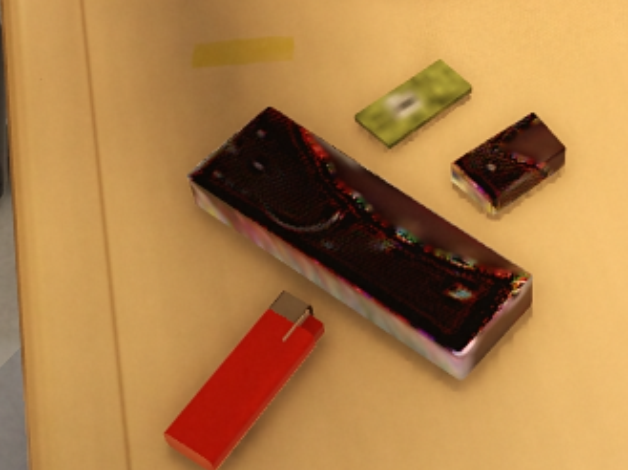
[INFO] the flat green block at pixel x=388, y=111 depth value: 0.729 m
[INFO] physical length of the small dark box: 0.048 m
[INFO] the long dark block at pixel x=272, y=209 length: 0.153 m
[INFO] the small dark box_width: 0.029 m
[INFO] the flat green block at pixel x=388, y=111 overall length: 0.052 m
